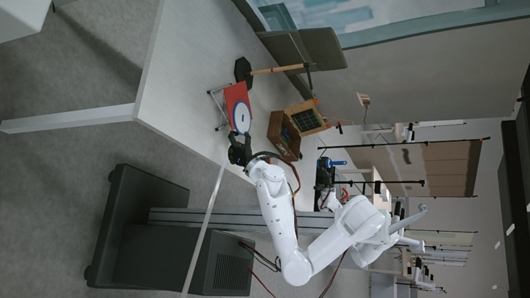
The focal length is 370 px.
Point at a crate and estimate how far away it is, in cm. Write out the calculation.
Location: (277, 117)
Edge pixels: (273, 145), (317, 109)
Size in pixels = sqrt((317 - 273)^2 + (145 - 109)^2) = 57 px
Physical size ≈ 28.8 cm
Depth = focal length * physical size / size in pixels = 370 * 28.8 / 57 = 186.9 cm
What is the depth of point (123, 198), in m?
1.776
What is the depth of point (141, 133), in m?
2.091
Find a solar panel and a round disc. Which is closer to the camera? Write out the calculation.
Solar panel: at (309, 121), depth ≈ 196.5 cm
Round disc: at (243, 111), depth ≈ 146.8 cm
Depths: 146.8 < 196.5
Closer: round disc
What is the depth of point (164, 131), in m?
1.169
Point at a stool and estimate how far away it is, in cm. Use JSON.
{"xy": [231, 98], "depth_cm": 139.7}
